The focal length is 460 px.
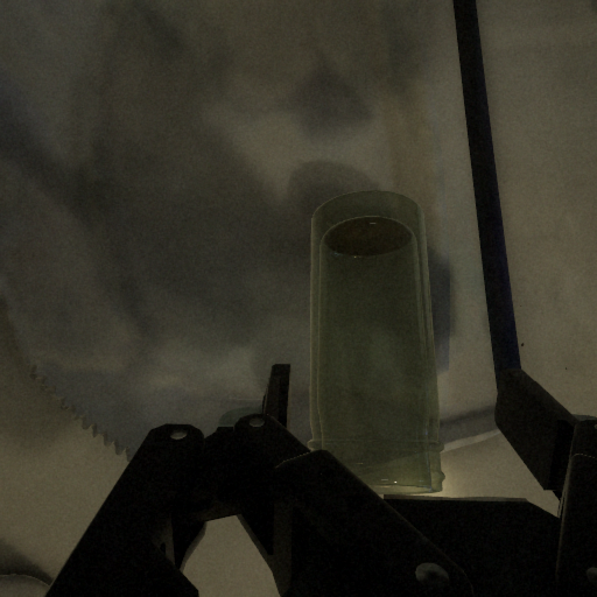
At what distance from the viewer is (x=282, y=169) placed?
0.205m

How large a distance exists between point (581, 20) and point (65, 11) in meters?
0.224

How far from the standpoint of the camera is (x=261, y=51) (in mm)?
204

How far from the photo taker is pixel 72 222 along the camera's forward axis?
18.9 centimetres

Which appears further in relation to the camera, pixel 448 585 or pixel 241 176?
pixel 241 176

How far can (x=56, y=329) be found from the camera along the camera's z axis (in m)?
0.169

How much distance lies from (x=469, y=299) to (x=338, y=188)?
0.248ft

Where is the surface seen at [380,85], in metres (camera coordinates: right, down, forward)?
(0.036, -0.094, 0.206)

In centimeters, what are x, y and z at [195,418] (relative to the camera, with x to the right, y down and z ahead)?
(-4.2, 4.9, 19.0)

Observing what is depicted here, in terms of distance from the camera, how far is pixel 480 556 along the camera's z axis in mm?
80

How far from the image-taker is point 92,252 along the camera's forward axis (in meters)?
0.194

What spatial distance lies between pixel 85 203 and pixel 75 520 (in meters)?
0.138

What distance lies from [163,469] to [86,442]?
0.419ft

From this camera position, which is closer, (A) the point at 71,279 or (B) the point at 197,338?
(A) the point at 71,279

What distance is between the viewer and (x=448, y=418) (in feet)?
0.663

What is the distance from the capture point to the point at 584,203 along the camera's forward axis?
21.6 cm

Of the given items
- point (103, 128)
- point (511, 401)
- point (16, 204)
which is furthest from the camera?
point (103, 128)
